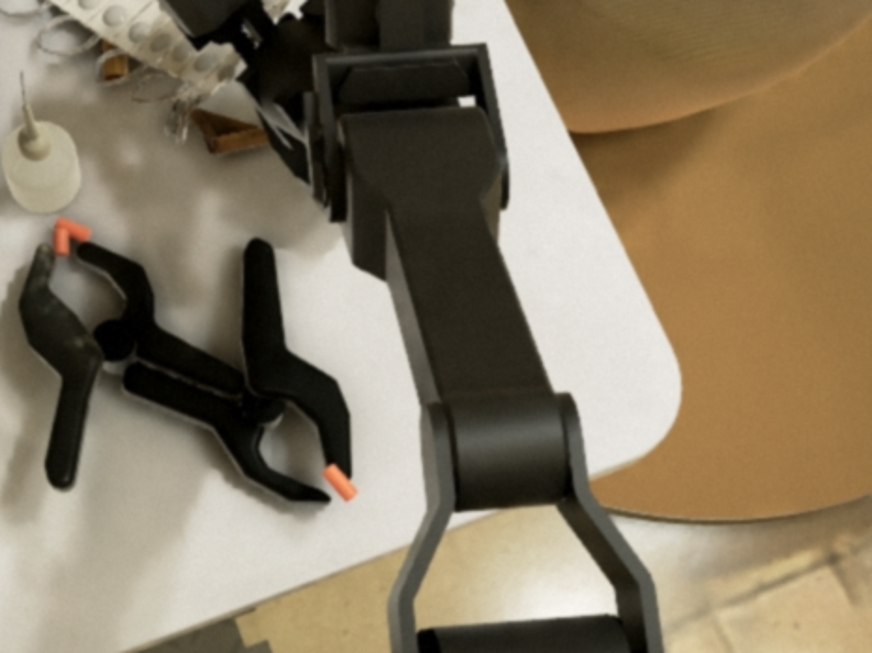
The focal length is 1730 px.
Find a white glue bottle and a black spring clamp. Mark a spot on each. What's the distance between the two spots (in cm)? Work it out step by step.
White glue bottle: at (43, 182), depth ~ 93.5 cm
Black spring clamp: at (227, 421), depth ~ 91.5 cm
Gap in the image plane ~ 16.1 cm
Depth gap = 93.5 - 91.5 = 2.0 cm
Total distance = sqrt(gap in the image plane**2 + depth gap**2) = sqrt(16.1**2 + 2.0**2) = 16.2 cm
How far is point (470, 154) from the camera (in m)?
0.704
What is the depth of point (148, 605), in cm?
90.3
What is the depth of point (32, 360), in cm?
94.7
